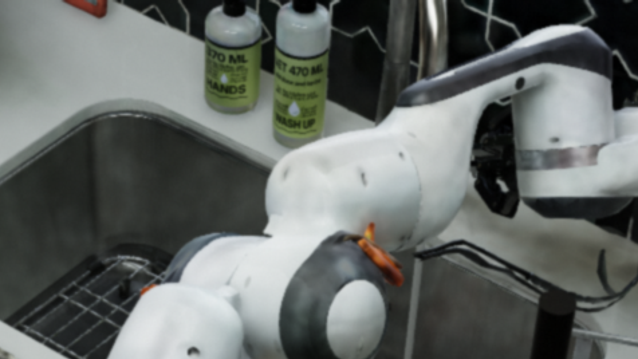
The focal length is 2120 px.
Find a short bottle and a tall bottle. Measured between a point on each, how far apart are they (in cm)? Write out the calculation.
Short bottle: pixel (225, 36), depth ≈ 248.0 cm
Tall bottle: pixel (306, 35), depth ≈ 240.2 cm
Offset in the image plane ≈ 9.6 cm
Depth offset = 248.0 - 240.2 = 7.8 cm
Distance = √(offset in the image plane² + depth offset²) = √(9.6² + 7.8²) = 12.4 cm
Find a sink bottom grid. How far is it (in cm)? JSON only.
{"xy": [123, 294], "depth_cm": 266.3}
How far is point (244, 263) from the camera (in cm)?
176.4
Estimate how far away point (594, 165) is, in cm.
200.1
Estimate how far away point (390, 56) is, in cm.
235.2
